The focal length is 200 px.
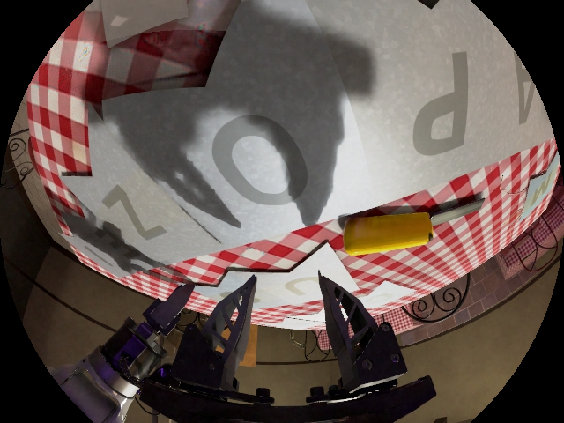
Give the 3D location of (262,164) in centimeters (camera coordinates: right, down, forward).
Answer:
(-1.1, -2.6, 10.6)

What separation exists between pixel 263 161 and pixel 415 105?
8.9cm

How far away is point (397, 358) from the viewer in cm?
6.3

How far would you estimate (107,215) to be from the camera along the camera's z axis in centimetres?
14.1

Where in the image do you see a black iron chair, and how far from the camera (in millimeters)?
(468, 280), 406 millimeters

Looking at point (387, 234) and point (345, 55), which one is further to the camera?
point (387, 234)

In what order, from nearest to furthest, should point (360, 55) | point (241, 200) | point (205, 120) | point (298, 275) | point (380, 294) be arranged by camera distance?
1. point (360, 55)
2. point (205, 120)
3. point (241, 200)
4. point (298, 275)
5. point (380, 294)

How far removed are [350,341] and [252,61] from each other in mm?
141

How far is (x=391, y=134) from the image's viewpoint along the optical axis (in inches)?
3.47

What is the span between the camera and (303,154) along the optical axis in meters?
0.10

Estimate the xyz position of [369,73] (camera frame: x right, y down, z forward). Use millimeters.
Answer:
(39, -61, 65)

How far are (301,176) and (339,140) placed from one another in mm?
31

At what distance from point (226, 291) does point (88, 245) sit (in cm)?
24.5

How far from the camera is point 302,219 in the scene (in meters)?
0.14

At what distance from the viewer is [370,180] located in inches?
4.47

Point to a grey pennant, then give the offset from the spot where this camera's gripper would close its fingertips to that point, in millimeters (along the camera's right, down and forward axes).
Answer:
(159, 239), offset (-126, -21, 22)

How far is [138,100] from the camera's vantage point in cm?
7.1

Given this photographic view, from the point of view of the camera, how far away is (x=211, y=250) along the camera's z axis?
18.1cm

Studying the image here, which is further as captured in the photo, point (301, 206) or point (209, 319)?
point (301, 206)
